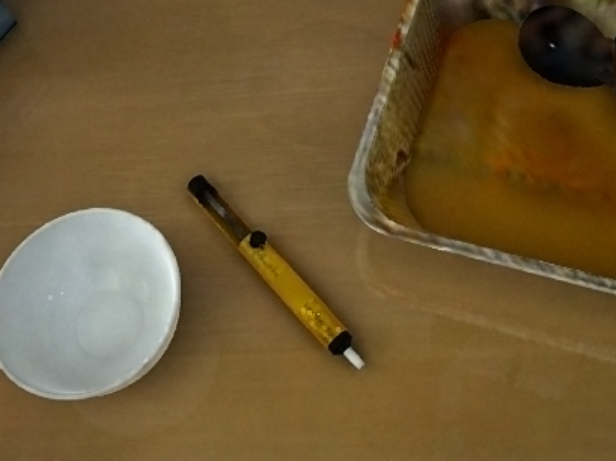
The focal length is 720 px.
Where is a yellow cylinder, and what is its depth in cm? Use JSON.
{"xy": [324, 326], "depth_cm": 48.5}
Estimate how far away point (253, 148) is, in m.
0.583
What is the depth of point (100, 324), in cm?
51.1
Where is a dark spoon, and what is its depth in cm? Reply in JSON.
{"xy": [544, 38], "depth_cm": 58.3}
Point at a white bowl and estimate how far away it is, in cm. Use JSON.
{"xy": [98, 273], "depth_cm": 52.3}
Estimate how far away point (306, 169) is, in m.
0.568
